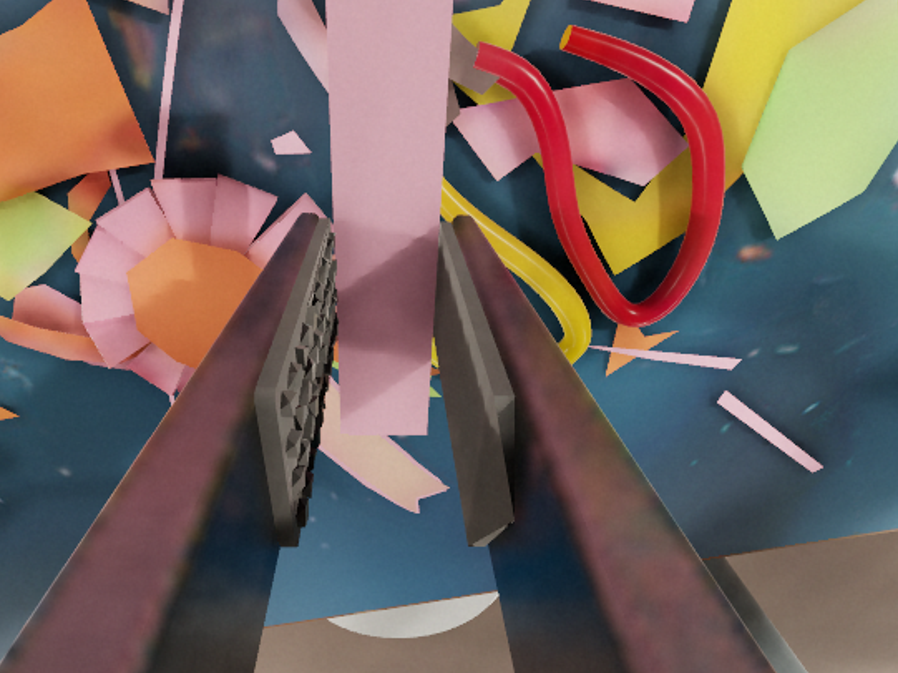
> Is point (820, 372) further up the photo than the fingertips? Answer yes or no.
No
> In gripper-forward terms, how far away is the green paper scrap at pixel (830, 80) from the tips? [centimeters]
About 5.3 cm
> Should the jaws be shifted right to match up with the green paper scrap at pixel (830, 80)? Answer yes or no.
Yes
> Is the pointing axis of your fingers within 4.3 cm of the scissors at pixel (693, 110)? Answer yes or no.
No
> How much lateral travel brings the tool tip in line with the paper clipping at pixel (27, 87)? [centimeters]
9.1 cm to the left
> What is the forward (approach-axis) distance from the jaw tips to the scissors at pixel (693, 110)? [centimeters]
About 4.4 cm
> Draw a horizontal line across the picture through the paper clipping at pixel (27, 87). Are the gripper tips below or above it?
Below
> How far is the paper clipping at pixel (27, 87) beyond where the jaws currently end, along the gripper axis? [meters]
About 0.045 m
